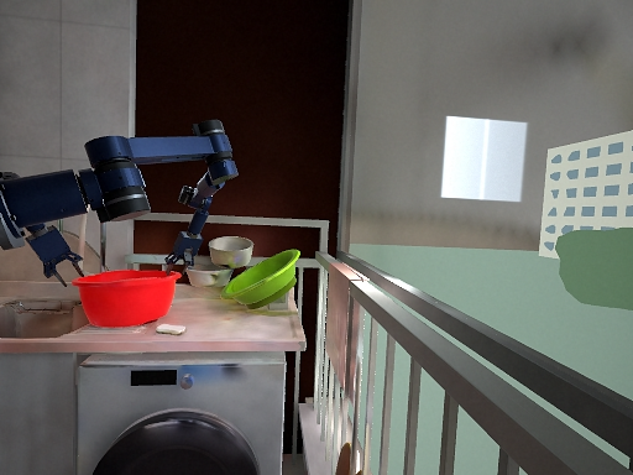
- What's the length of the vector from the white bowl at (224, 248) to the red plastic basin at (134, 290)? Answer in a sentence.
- Taking depth into account, the white bowl at (224, 248) and the red plastic basin at (134, 290) are 60.3 centimetres apart.
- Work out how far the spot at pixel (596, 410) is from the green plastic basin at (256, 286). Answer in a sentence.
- The straight-line distance between the spot at pixel (596, 410) and the green plastic basin at (256, 286) is 108.0 centimetres.
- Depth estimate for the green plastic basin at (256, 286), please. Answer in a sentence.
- The depth of the green plastic basin at (256, 286) is 134.4 centimetres.
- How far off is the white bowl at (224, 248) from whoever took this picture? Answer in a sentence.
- The white bowl at (224, 248) appears at a camera distance of 176.8 centimetres.
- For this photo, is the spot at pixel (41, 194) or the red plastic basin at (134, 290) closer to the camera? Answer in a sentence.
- Between the red plastic basin at (134, 290) and the spot at pixel (41, 194), the nearer to the camera turns out to be the spot at pixel (41, 194).
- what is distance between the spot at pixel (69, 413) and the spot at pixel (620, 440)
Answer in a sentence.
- The vector from the spot at pixel (69, 413) to the spot at pixel (620, 440) has a length of 129.3 centimetres.
